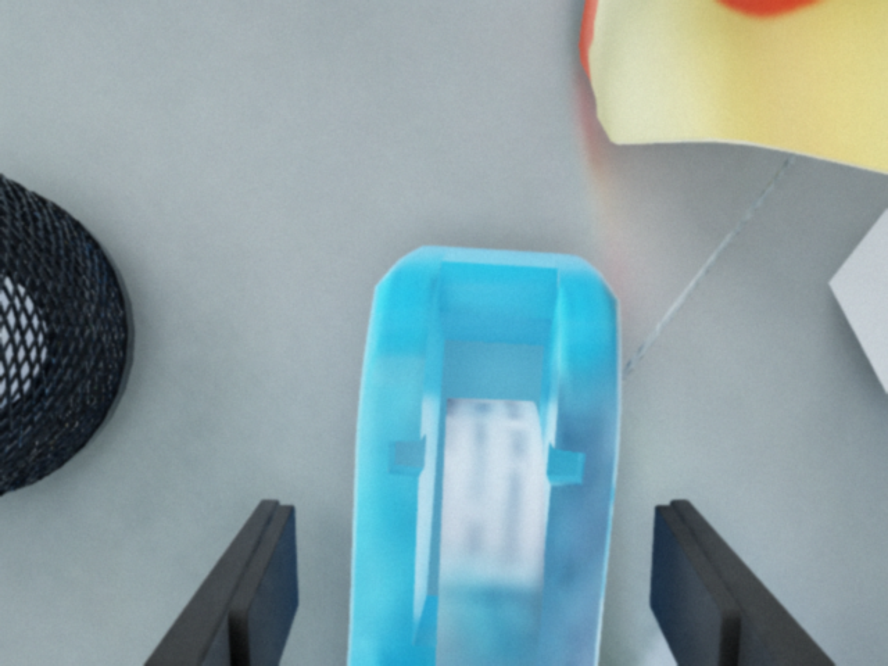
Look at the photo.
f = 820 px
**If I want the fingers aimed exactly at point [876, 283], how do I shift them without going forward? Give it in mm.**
right 94 mm; up 51 mm

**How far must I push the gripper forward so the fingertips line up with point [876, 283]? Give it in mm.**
34 mm

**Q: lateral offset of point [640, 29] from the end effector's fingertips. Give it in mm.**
right 30 mm

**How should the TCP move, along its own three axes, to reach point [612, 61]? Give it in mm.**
right 28 mm; up 98 mm; forward 18 mm

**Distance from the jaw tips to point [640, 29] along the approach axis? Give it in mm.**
5 mm

